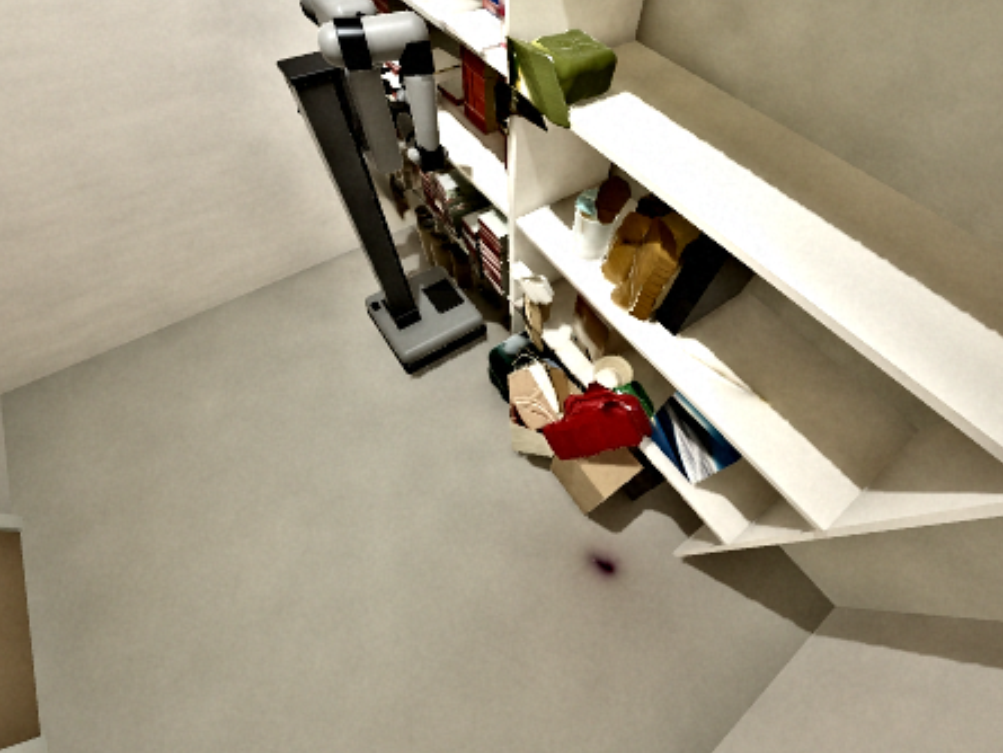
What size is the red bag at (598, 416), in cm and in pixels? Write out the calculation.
Physical size ≈ 34.9 cm
Edge pixels: (543, 429), (641, 407)
Size in pixels = √((641 - 543)² + (429 - 407)²) = 100 px
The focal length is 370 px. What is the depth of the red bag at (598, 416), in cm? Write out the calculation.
Distance = focal length · physical size / size in pixels = 370 · 34.9 / 100 = 129.1 cm
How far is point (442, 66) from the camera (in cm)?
138.8
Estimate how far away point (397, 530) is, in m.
1.589
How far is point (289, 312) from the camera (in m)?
2.103
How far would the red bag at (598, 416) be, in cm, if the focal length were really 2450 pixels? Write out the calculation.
Distance = focal length · physical size / size in pixels = 2450 · 34.9 / 100 = 855.0 cm
